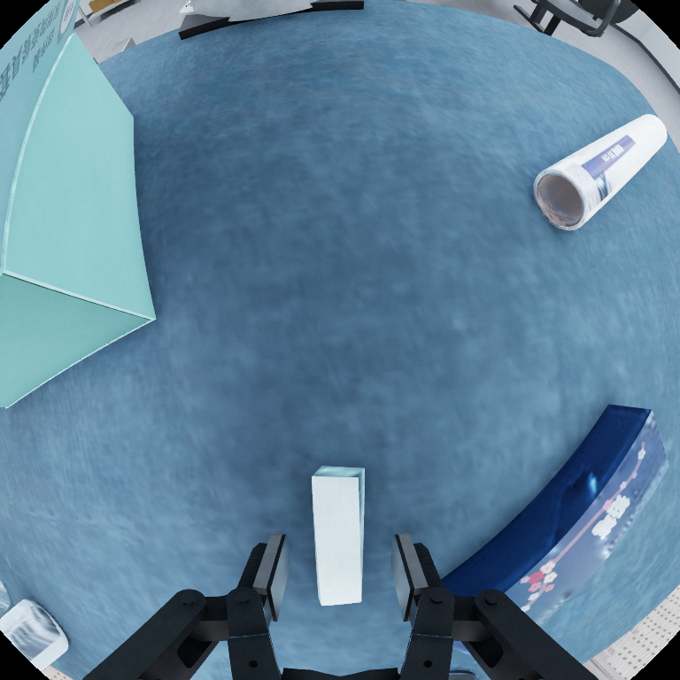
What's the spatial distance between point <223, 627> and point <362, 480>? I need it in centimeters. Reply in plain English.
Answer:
The direct distance between point <223, 627> and point <362, 480> works out to 8.5 centimeters.
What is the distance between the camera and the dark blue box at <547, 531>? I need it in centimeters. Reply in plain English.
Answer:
The dark blue box at <547, 531> is at a depth of 10.3 centimeters.
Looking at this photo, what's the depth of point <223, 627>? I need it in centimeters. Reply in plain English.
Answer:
From where the picture was taken, point <223, 627> is about 6.5 centimeters away.
